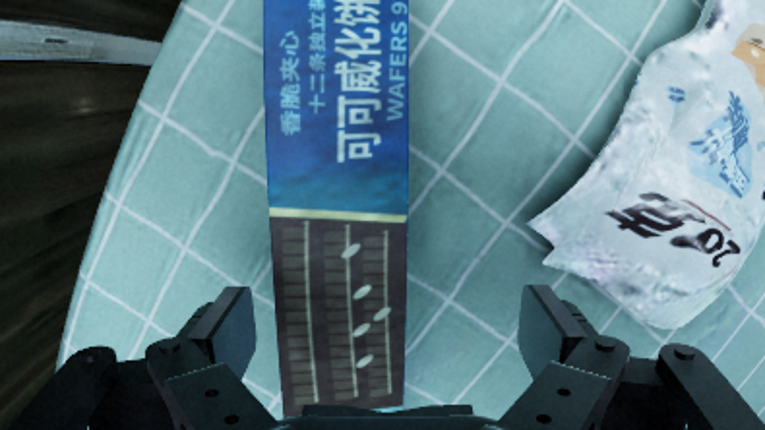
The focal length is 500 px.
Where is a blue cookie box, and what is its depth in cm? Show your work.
Location: (347, 144)
Edge pixels: (267, 187), (408, 187)
Span in pixels = 408 - 267 = 141 px
True span ≈ 4.8 cm
Distance = focal length * true span / span in pixels = 500 * 4.8 / 141 = 17.0 cm
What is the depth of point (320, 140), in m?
0.16
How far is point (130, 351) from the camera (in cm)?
24.3
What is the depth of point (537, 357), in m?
0.13
